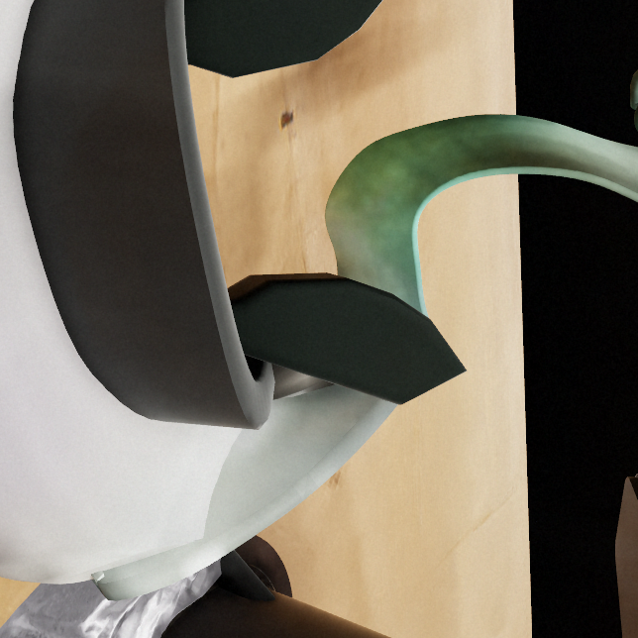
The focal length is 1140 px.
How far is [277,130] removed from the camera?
344mm

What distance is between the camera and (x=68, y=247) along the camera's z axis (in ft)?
0.785

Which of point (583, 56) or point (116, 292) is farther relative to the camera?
point (583, 56)

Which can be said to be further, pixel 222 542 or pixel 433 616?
pixel 433 616

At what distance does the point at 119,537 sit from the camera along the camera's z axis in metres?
0.269

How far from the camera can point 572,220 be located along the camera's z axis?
2.727 ft

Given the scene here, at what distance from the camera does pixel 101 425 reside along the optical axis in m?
0.266

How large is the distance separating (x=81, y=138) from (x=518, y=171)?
114mm

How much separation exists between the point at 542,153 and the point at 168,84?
0.115 meters

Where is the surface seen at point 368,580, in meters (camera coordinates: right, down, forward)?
(0.019, 0.102, 0.454)

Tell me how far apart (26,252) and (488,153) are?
0.395ft

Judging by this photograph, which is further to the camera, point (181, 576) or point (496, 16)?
point (496, 16)

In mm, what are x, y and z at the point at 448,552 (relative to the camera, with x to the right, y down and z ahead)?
(57, 103, 510)

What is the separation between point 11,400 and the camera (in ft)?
0.797

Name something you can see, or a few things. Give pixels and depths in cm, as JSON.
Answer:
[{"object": "curved white shell", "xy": [64, 134], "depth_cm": 22.5}]

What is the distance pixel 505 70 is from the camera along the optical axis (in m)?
0.456

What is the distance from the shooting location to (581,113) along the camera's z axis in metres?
0.698

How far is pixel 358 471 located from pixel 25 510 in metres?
0.189
